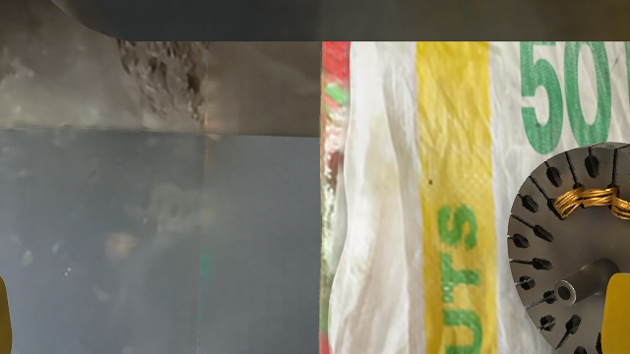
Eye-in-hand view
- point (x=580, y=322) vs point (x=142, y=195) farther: Point (x=142, y=195)
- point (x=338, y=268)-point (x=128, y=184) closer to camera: Point (x=338, y=268)
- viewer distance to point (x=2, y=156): 0.748 metres
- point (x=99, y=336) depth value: 0.718 metres
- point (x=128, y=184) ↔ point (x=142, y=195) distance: 0.018 metres
